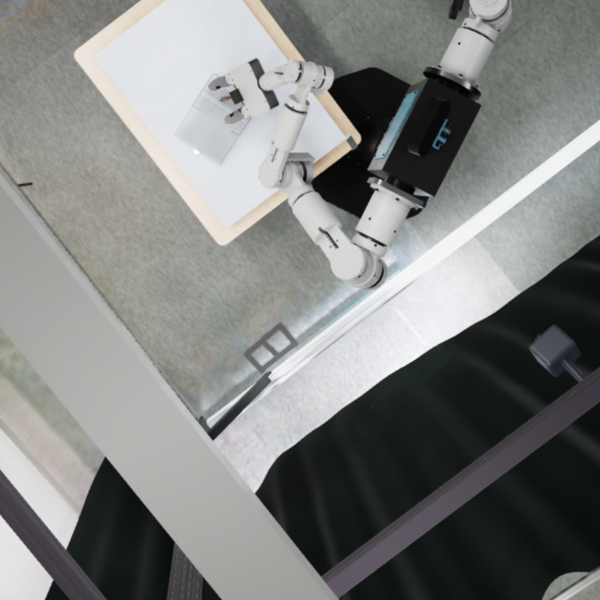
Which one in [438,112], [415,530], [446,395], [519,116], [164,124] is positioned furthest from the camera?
[519,116]

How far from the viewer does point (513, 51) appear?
389.7 cm

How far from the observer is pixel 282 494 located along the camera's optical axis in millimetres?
3582

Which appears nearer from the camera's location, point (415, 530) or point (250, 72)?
point (415, 530)

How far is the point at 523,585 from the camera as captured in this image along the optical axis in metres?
2.059

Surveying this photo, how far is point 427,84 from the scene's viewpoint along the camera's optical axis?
269.2cm

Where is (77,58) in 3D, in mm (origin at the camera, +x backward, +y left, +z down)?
(-3189, 725, -784)

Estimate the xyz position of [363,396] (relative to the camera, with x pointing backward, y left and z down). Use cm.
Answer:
(-398.4, -25.4, 38.7)

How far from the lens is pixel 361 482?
3.188 meters

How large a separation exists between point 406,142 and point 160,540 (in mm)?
1740

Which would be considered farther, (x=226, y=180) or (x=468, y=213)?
(x=468, y=213)

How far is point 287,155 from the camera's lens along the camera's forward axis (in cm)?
284.2

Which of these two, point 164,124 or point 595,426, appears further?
point 164,124

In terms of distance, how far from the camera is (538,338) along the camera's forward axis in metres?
1.947

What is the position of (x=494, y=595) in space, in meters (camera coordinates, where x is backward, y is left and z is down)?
(-2.163, -0.418, 0.635)

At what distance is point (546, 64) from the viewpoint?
391.3cm

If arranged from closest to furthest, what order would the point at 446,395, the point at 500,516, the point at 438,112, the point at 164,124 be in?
1. the point at 500,516
2. the point at 438,112
3. the point at 164,124
4. the point at 446,395

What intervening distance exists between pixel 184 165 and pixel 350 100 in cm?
74.8

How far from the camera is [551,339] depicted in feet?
6.349

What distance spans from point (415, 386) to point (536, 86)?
4.254 ft

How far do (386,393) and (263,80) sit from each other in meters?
1.451

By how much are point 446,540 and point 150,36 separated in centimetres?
180.7

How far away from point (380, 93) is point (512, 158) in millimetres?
665
